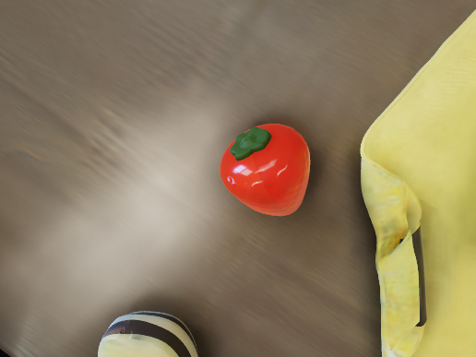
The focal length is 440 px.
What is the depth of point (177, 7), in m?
0.212
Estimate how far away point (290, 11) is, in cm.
20.3
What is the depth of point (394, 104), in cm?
20.1
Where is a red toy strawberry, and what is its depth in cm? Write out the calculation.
Position in the image: (258, 160)
Opposite edges: (256, 211), (274, 123)
Span in pixels = sqrt((274 - 256)**2 + (211 - 123)**2) = 90 px
Physical span ~ 4.0 cm
Distance = focal length * physical span / span in pixels = 440 * 4.0 / 90 = 19.6 cm
